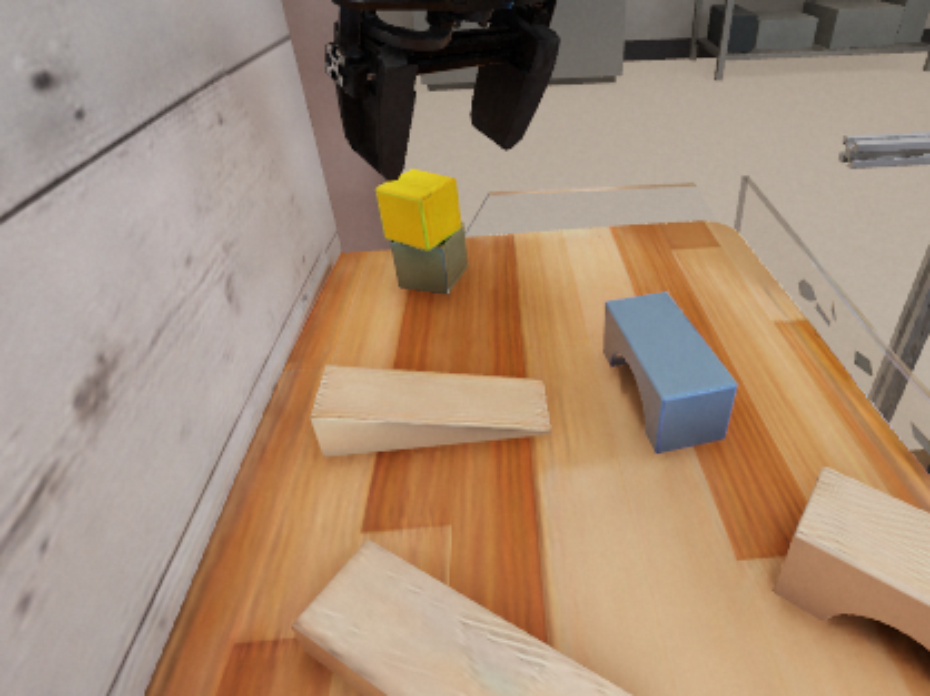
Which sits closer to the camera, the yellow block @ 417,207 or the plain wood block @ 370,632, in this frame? plain wood block
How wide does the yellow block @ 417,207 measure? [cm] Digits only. 3.8
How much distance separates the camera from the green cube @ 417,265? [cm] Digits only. 30.1
